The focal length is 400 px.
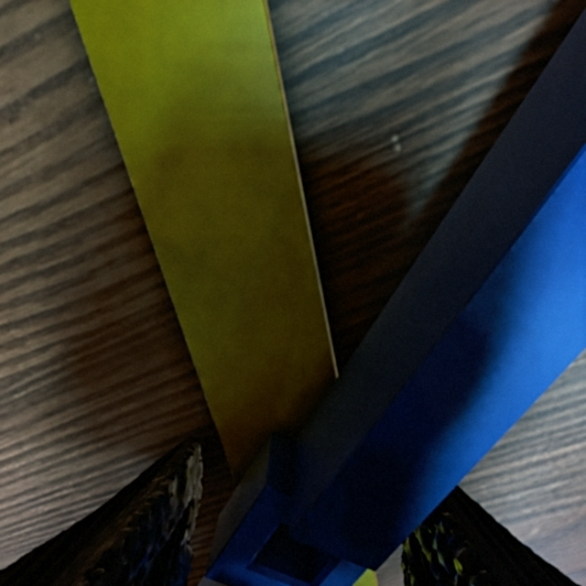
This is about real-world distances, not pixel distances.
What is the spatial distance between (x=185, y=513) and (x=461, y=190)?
0.08 metres

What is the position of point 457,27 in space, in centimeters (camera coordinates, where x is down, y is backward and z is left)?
(-4.1, -6.2, -2.6)

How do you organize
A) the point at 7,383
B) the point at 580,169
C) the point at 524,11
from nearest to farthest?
the point at 580,169, the point at 524,11, the point at 7,383

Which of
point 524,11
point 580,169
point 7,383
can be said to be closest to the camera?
point 580,169

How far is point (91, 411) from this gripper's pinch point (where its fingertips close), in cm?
5.2

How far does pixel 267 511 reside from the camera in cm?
7.0

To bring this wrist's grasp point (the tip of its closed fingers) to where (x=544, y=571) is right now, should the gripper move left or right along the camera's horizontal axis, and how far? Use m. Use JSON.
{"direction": "right", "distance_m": 0.032}

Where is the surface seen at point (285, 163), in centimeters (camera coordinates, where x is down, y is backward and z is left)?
(-2.0, -6.1, 0.1)

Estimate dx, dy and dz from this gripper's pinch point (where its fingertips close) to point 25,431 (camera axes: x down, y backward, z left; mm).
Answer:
(-9, -4, 67)

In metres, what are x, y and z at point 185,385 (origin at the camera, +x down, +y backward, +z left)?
(0.021, -0.090, 0.024)

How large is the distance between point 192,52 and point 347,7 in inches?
1.01

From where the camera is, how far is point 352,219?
0.244 feet

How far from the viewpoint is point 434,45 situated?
0.06 metres

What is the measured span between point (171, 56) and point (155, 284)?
4.2 centimetres

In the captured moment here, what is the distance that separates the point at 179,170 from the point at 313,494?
5.4 centimetres

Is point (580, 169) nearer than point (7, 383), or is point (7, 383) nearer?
point (580, 169)

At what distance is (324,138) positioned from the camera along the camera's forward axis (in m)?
0.07

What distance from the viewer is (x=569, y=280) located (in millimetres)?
44

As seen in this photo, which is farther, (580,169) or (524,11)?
(524,11)

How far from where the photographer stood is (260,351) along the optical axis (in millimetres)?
73

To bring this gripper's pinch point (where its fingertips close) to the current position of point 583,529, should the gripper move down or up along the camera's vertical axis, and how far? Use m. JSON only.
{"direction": "down", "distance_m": 0.018}

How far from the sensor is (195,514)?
89 mm

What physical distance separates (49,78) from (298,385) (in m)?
0.07

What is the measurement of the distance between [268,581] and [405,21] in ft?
0.33

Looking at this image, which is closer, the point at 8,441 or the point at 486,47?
the point at 486,47

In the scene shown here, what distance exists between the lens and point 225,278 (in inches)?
2.69

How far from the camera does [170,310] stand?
0.08m
